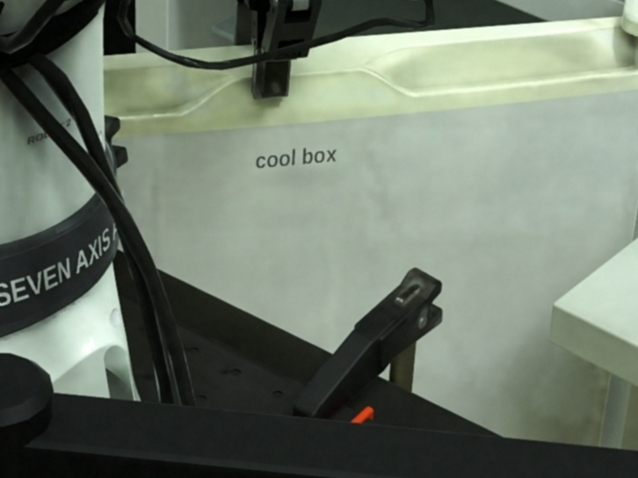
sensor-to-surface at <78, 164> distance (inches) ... 28.5
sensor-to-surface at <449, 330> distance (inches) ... 53.4
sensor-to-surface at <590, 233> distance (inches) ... 52.7
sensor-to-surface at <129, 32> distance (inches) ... 40.5
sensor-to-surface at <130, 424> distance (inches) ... 17.8
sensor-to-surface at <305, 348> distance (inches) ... 39.8
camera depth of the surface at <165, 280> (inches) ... 41.4
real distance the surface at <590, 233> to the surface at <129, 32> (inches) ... 16.7
